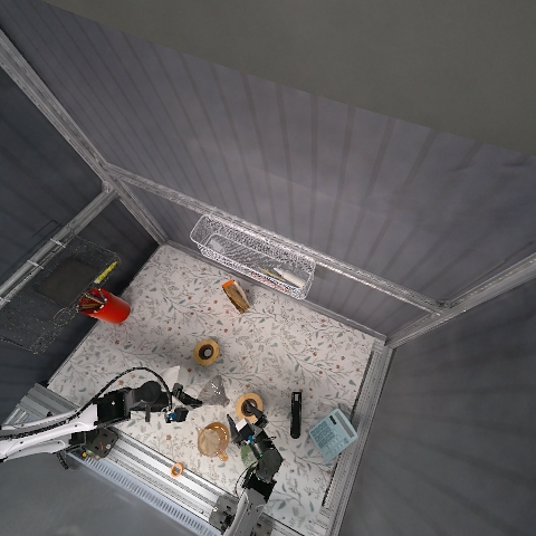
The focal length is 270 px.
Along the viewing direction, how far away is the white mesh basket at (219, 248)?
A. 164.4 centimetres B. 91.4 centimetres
B
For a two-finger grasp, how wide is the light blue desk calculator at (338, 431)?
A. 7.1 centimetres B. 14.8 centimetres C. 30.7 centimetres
B
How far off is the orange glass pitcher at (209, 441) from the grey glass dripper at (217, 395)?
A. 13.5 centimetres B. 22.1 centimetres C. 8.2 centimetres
B
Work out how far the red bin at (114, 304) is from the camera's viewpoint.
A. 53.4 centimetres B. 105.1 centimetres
B
